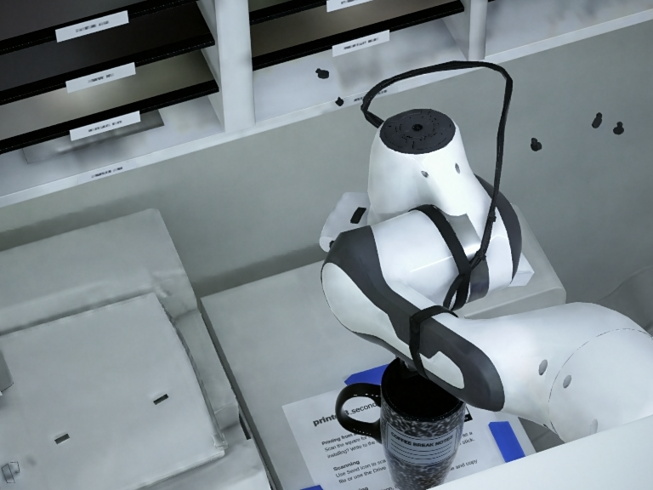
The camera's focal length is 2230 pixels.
> How distant is pixel 652,115 from pixel 355,116?
A) 0.3 metres B) 0.5 metres
B
> Is pixel 355,116 nearer than 2 metres to the camera or not?
A) Yes B) No
B
> Estimate depth: pixel 63,359.
A) 1.1 metres B) 2.4 metres C) 1.6 metres D) 0.7 metres
B
> What distance separates pixel 652,115 from the camera?
A) 10.8 metres B) 3.0 metres C) 5.7 metres D) 1.5 metres
B
> Let me know the depth of pixel 313,364.
A) 1.7 metres B) 2.5 metres C) 5.6 metres D) 3.8 metres
B
> For this image, determine the depth of pixel 204,186.
A) 2.7 metres B) 1.7 metres C) 1.1 metres D) 4.4 metres
A
